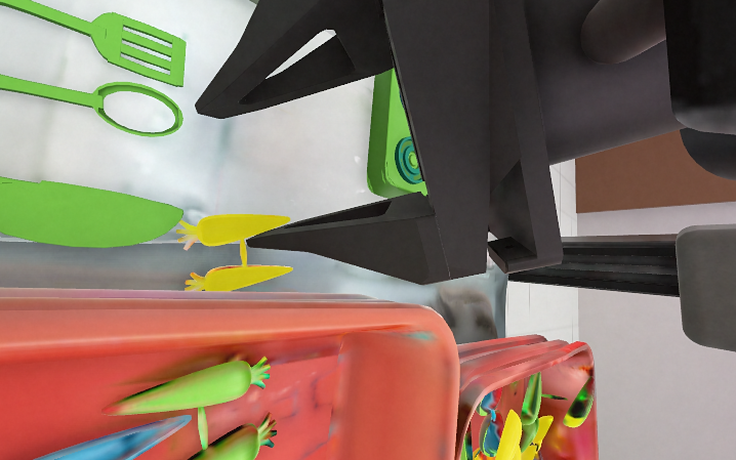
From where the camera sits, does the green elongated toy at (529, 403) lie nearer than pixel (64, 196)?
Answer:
no
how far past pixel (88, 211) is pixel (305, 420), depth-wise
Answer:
2.2 cm
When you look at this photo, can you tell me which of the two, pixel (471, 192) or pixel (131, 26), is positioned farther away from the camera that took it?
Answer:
pixel (131, 26)
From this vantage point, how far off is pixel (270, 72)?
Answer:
8.7 cm
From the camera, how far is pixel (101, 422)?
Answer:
7.3 cm
